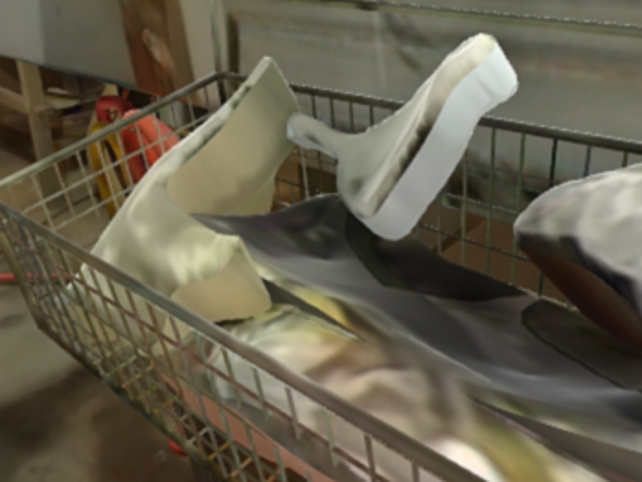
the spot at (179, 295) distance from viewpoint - 20.7 cm
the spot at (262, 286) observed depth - 19.7 cm
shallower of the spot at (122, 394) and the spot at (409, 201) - the spot at (409, 201)
